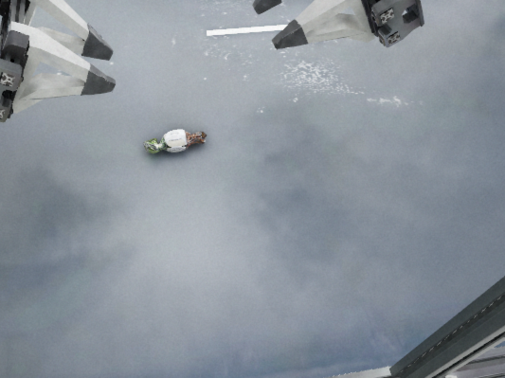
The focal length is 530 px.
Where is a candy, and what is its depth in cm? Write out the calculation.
Pixel: (173, 136)
Edge pixels: (145, 151), (203, 131)
Size in pixels = sqrt((203 - 145)^2 + (151 - 131)^2) = 61 px
True size ≈ 6.1 cm
Depth = focal length * true size / size in pixels = 530 * 6.1 / 61 = 53.0 cm
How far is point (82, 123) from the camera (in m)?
0.550
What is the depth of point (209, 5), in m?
0.667
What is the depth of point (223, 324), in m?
0.440
